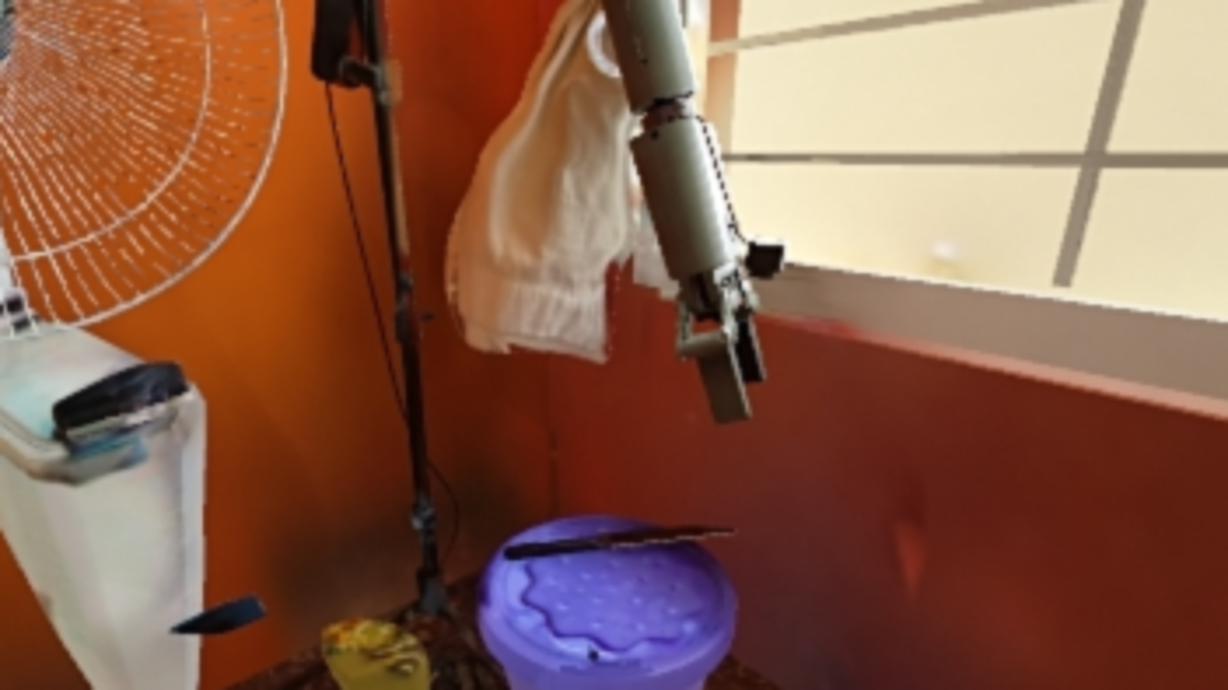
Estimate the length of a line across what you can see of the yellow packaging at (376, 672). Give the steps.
Actual size ≈ 9.6 cm
Endpoints: (333, 672), (430, 672)
Size in pixels = 430 - 333 = 97 px
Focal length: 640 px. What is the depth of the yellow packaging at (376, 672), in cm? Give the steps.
Depth = focal length × actual size / size in pixels = 640 × 9.6 / 97 = 63.3 cm
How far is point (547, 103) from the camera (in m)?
0.69
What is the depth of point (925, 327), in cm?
52.4
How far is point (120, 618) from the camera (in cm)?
41.1
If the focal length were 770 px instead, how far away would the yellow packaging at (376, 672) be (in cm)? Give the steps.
Depth = focal length × actual size / size in pixels = 770 × 9.6 / 97 = 76.2 cm
